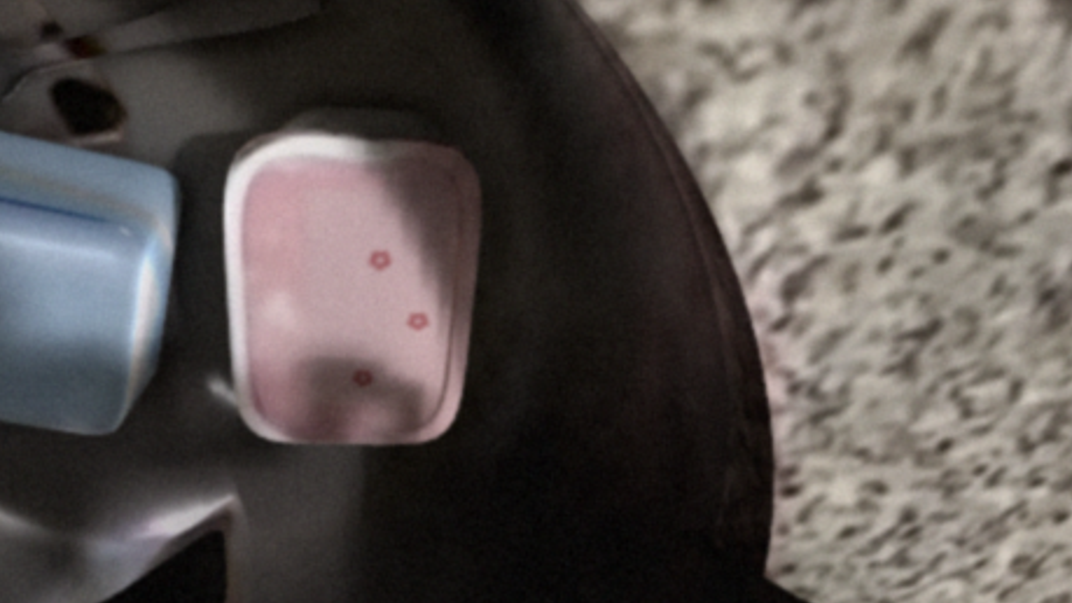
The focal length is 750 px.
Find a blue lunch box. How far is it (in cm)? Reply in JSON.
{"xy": [1, 230], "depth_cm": 22.6}
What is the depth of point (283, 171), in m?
0.201
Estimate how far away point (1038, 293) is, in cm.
11.8
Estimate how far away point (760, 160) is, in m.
0.105
